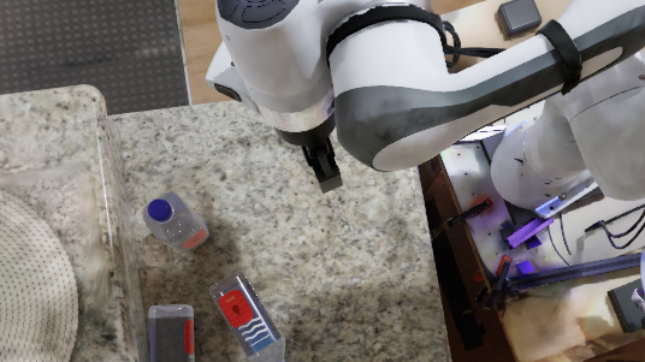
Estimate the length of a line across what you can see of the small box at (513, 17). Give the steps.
Physical span: about 7.3 cm
Edges: (500, 22), (537, 9)
Span in pixels = sqrt((537 - 500)^2 + (22 - 9)^2) = 39 px
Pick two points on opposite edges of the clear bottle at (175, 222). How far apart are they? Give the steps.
Physical span: about 6.5 cm
Edges: (158, 239), (191, 207)
Span in pixels = sqrt((191 - 158)^2 + (239 - 207)^2) = 46 px
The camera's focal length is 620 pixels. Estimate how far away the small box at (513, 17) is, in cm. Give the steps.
Depth = focal length * physical span / span in pixels = 620 * 7.3 / 39 = 116.1 cm
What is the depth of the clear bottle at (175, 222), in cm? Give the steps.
Depth = focal length * physical span / span in pixels = 620 * 6.5 / 46 = 87.6 cm
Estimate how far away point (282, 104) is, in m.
0.564
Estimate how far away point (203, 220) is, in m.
1.013
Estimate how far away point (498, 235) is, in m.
1.166
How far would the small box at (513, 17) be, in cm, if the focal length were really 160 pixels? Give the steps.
Depth = focal length * physical span / span in pixels = 160 * 7.3 / 39 = 29.9 cm
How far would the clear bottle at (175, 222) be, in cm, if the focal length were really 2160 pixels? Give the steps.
Depth = focal length * physical span / span in pixels = 2160 * 6.5 / 46 = 305.2 cm
